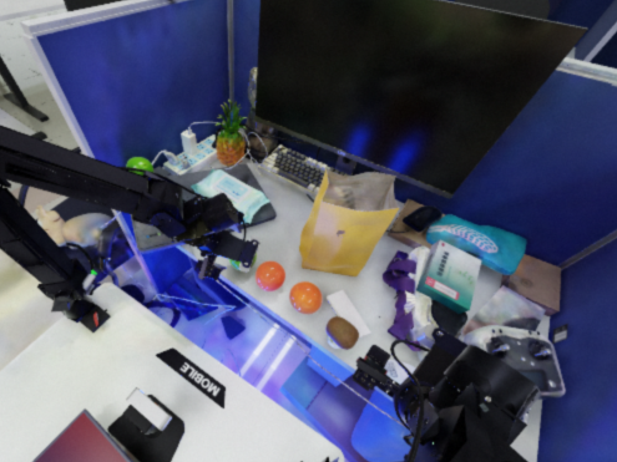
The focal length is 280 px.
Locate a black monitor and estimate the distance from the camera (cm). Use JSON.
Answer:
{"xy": [404, 79], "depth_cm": 69.0}

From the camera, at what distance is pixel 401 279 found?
755mm

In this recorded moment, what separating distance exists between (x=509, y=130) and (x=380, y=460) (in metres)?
0.936

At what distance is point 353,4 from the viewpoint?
2.098 ft

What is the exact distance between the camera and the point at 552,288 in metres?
0.874

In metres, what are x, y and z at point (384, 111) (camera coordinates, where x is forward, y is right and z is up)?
(0.747, 0.153, 0.279)

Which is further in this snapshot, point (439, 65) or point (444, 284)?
point (444, 284)

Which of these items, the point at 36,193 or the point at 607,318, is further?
the point at 36,193

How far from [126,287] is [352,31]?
56.17 inches

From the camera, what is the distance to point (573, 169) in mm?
798

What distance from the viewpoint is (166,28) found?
2.379 ft

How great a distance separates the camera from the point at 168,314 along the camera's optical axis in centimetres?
128.7

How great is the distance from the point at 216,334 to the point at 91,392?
0.865 m

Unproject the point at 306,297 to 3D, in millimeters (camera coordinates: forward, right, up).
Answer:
(637, -27, -158)

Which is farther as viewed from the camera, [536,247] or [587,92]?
[536,247]

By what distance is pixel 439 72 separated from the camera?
2.170 feet

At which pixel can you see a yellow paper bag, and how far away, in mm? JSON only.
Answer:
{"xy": [342, 217], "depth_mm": 576}

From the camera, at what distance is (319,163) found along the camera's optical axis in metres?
1.009

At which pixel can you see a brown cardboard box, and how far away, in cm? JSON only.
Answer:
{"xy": [547, 277], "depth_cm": 89.8}

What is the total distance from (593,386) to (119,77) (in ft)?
3.994
